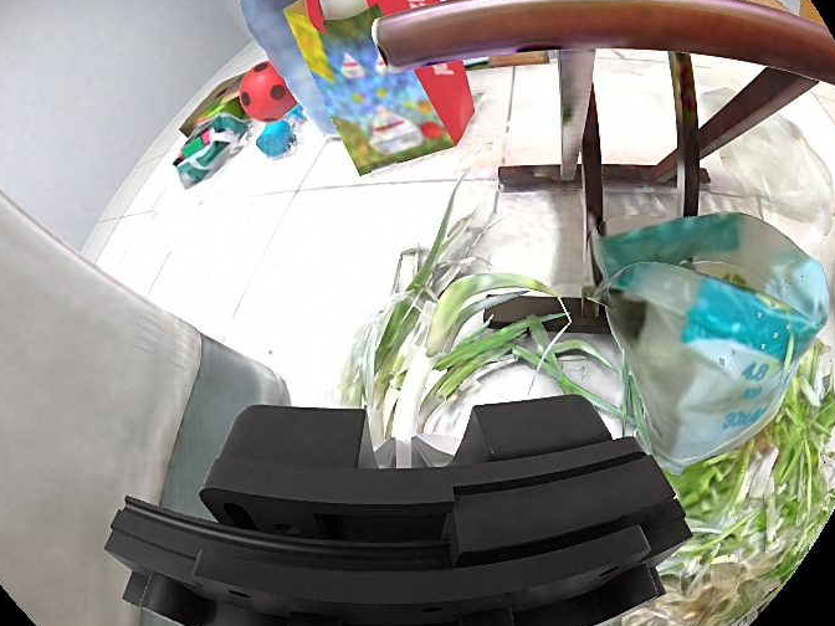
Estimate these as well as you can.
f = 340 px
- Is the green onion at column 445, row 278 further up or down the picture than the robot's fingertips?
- up
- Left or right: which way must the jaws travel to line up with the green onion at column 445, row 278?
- right
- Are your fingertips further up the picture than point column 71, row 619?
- yes
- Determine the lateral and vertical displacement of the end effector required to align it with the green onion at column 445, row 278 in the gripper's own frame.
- right: 0.062 m and down: 0.040 m
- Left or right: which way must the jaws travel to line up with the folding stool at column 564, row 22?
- right
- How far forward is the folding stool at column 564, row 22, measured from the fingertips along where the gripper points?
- 0.030 m
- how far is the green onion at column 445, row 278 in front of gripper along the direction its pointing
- 0.277 m
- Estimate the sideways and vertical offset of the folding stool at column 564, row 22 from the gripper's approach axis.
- right: 0.066 m and up: 0.184 m
